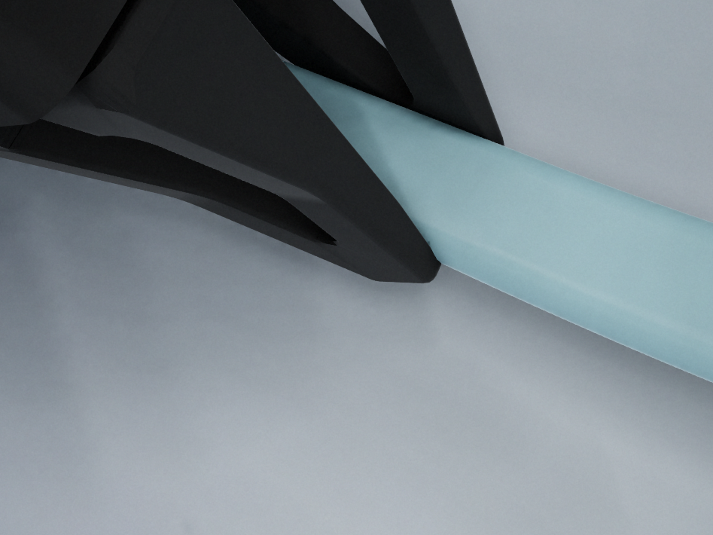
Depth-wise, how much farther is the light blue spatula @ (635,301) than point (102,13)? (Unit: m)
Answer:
~0.052 m
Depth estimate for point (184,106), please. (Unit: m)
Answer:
~0.211 m
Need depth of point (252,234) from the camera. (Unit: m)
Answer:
~0.304 m
